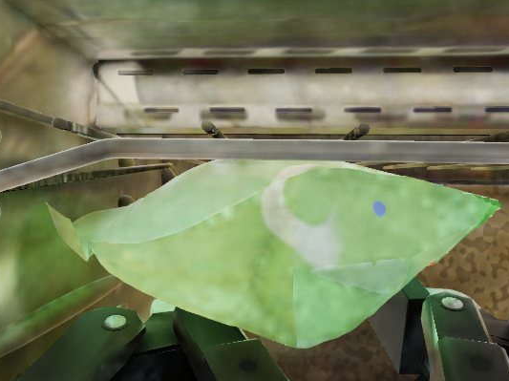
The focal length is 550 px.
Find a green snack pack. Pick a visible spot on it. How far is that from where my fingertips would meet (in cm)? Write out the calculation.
Where the fingertips would meet: pixel (292, 268), depth: about 17.2 cm
Green snack pack: pixel (249, 239), depth: about 10.9 cm
Ahead = object depth - fingertip depth = 10.9 - 17.2 = -6.3 cm
Right of the fingertips: about -1.6 cm
Down from the fingertips: about -1.5 cm
Distance = sqrt(ahead^2 + right^2 + down^2) = sqrt((-6.3)^2 + (-1.6)^2 + (-1.5)^2) = 6.7 cm
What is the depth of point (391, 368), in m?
0.265
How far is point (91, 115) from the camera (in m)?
0.167
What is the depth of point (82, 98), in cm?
16.0
